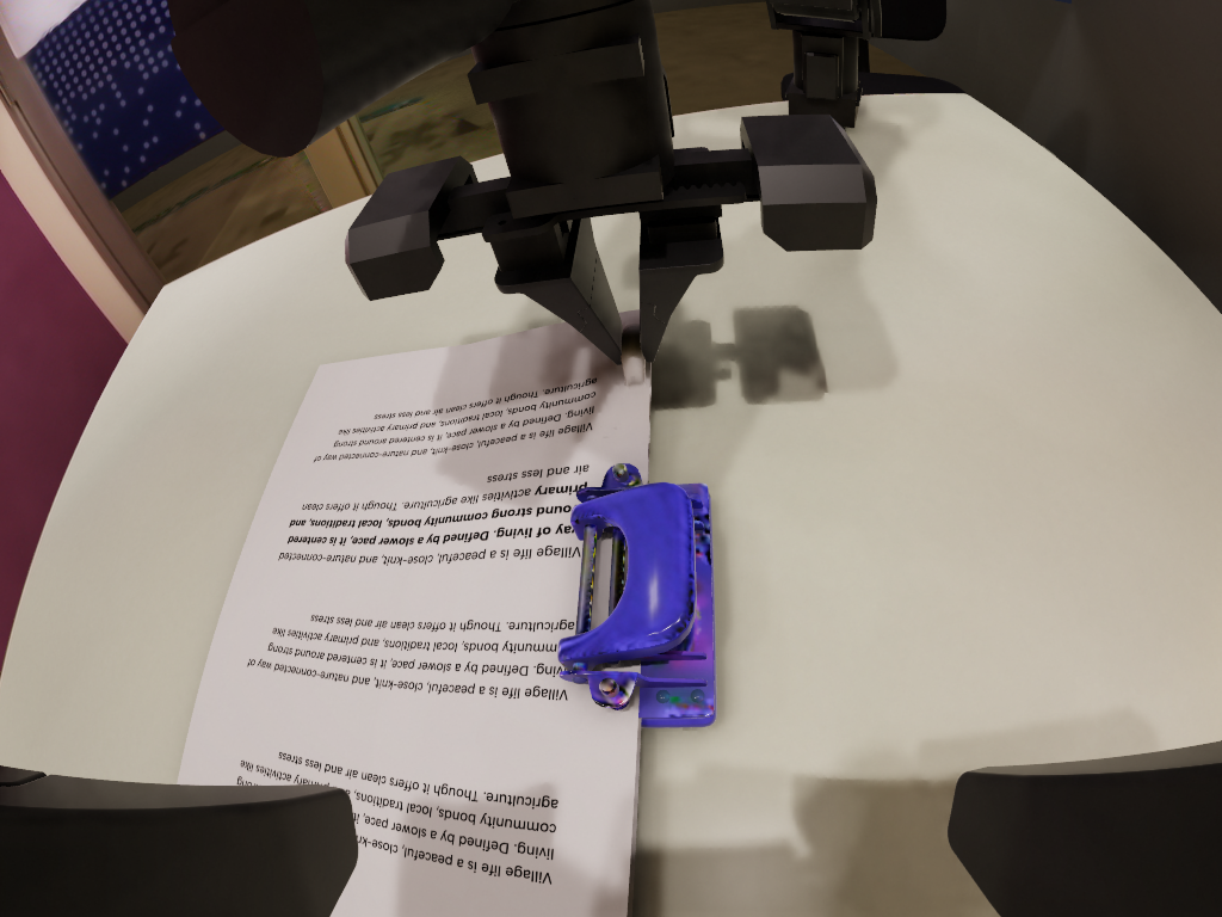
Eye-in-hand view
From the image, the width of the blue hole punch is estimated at 48 mm.
